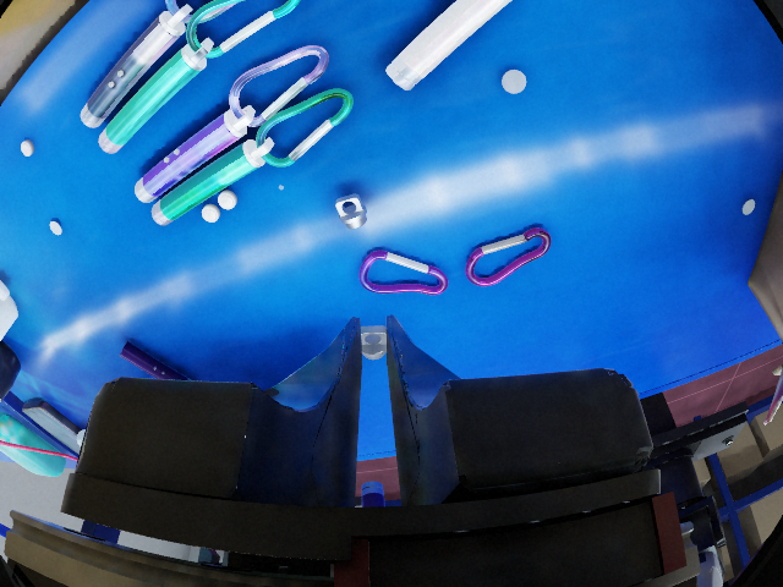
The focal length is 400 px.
Q1. Need the left-right offset of the purple mini flashlight at x=152, y=180 wrt the fingertips. In m, please. No need to be exact.
A1. 0.10 m left

Q2. camera to the green carabiner at x=283, y=164 distance pls
In m, please. No need to be exact.
A2. 0.16 m

Q3. Work out how far the gripper fingertips are from the green mini flashlight at x=224, y=174. In m, please. No need to be exact.
A3. 0.08 m

